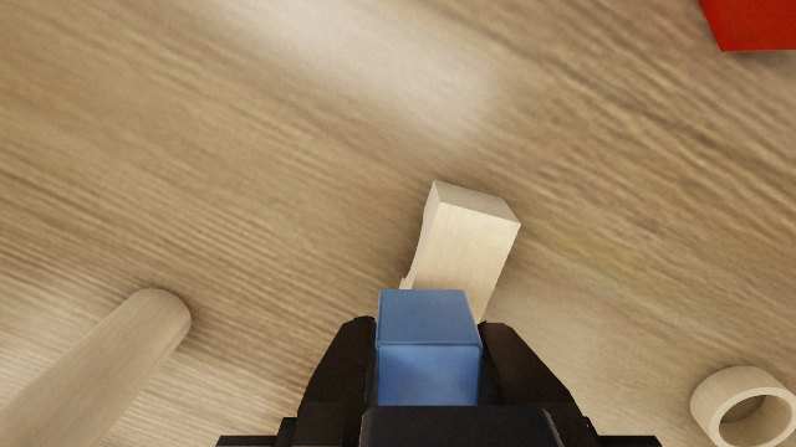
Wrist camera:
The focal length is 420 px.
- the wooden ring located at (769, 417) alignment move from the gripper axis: 173mm right and 75mm down.
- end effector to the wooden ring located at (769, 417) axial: 48mm.
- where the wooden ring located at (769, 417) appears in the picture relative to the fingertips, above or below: Below.
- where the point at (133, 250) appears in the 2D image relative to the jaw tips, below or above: Above.
